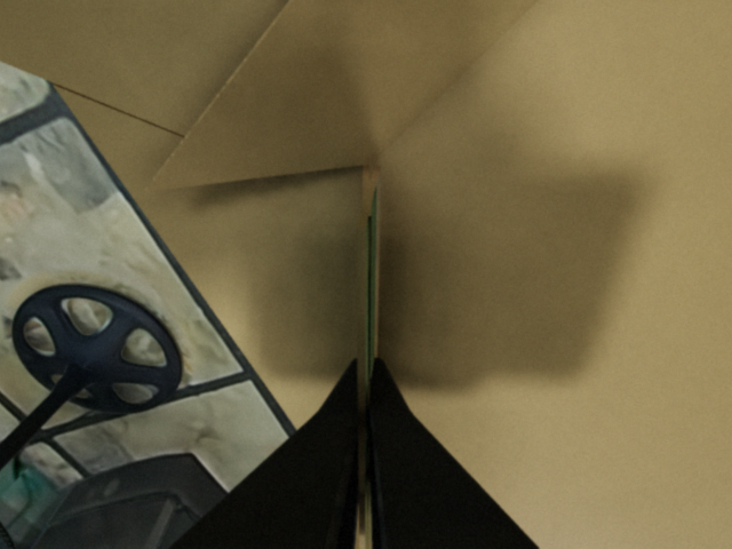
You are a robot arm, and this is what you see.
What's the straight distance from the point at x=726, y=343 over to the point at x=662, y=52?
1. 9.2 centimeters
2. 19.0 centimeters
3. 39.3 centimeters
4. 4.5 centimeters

1.

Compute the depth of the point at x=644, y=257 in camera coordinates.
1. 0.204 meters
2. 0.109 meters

2.

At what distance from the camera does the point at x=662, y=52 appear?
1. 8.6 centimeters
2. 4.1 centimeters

1.

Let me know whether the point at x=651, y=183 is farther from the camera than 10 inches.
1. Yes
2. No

2.

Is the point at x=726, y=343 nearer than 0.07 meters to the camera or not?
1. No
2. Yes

1.

